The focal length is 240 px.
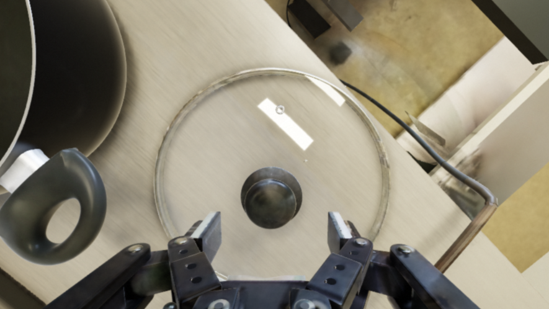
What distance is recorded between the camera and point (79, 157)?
0.542ft

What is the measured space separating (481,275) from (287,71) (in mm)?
316

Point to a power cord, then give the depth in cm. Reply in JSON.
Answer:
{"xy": [491, 208], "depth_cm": 22.3}

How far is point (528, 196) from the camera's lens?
118.9 cm

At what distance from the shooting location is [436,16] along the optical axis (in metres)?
1.08

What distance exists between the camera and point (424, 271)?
0.09 meters

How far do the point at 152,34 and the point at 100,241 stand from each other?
0.23 meters

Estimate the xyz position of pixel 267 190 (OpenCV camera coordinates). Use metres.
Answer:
(-0.006, 0.030, 0.208)

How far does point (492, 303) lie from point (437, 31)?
1.21 metres

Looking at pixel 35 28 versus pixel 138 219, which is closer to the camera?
pixel 35 28

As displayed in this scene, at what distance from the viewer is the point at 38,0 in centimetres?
15.1

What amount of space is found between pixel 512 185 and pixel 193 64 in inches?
39.28

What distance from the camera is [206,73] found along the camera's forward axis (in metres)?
0.25

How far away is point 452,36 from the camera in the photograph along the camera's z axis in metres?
1.09

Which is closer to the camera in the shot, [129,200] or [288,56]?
[288,56]

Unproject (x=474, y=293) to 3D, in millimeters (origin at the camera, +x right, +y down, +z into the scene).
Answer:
(232, 161, 276)

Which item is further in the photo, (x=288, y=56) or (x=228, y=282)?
(x=288, y=56)

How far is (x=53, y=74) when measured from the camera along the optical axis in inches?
6.43
